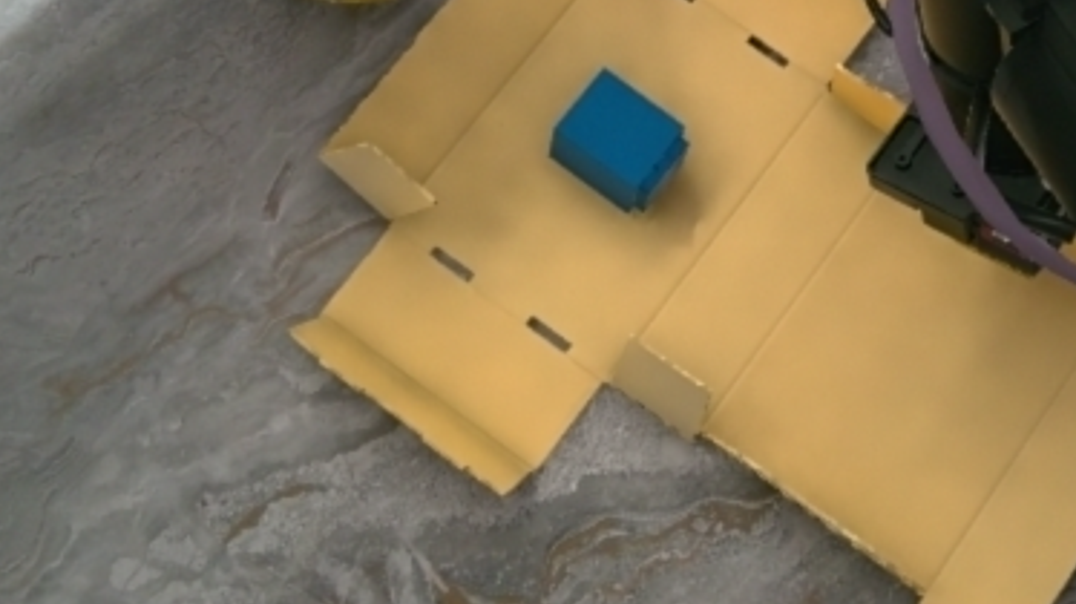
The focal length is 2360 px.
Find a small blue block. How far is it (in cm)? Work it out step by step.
Pixel: (628, 148)
Opposite edges: (570, 106), (669, 180)
Size in the image = √((669 - 570)² + (180 - 106)²) = 124 px
True size ≈ 4.6 cm
Depth = focal length × true size / size in the image = 2360 × 4.6 / 124 = 87.5 cm
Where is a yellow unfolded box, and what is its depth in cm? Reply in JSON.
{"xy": [758, 234], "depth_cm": 90.3}
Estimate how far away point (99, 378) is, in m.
0.847
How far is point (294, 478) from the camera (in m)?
0.846
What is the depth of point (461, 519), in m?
0.851
